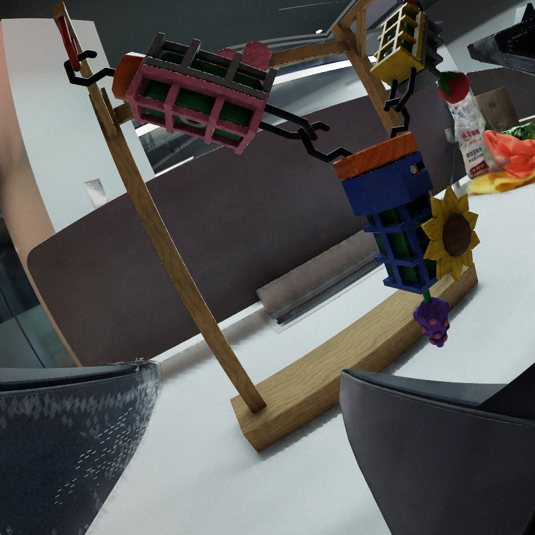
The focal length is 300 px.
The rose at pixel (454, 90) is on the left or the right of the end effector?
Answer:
right
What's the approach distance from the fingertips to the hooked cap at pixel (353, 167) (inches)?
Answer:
roughly 2.7 in
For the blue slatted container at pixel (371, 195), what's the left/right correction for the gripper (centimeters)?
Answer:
right by 6.3 cm
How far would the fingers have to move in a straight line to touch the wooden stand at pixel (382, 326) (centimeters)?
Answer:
roughly 26.0 cm
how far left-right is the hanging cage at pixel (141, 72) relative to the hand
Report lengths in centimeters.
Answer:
left by 5.2 cm
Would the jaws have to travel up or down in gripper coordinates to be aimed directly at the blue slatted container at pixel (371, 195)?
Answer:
up
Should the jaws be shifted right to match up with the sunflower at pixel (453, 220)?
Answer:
yes
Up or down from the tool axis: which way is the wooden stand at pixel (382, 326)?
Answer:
down
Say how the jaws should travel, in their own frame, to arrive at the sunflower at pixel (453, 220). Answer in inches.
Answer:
right by 4.0 in / up by 2.4 in / forward by 1.9 in
